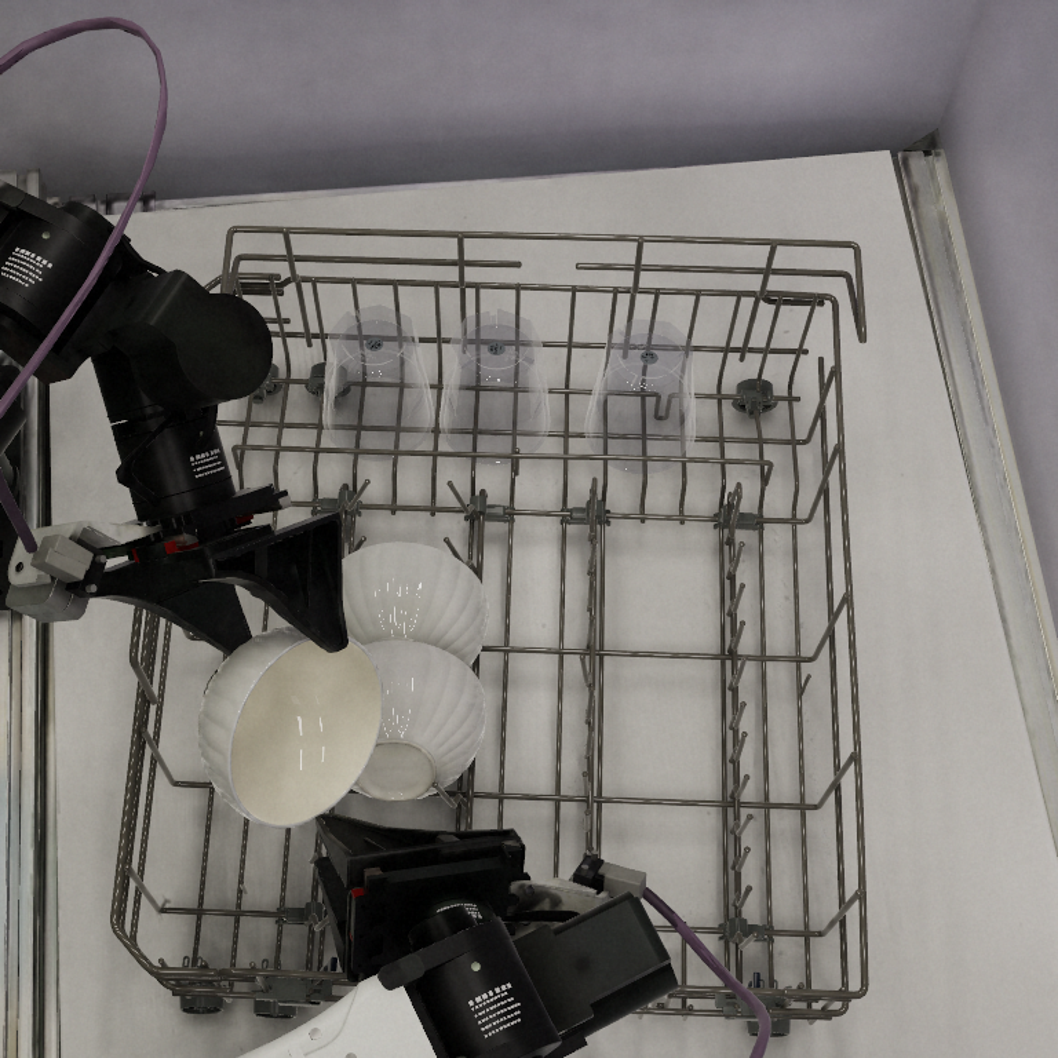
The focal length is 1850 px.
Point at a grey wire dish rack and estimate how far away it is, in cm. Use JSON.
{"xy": [736, 927], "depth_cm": 123.8}
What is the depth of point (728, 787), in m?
1.334
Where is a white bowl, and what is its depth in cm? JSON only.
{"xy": [303, 761], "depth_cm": 113.3}
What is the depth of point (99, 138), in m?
1.504
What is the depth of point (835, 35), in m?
1.474
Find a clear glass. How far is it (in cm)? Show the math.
Position in the image: (481, 396)
Edge pixels: (443, 380), (546, 380)
Size in the image = 546 - 443 = 103 px
Actual size ≈ 7.5 cm
Distance = focal length · actual size / size in the image = 1850 · 7.5 / 103 = 134.7 cm
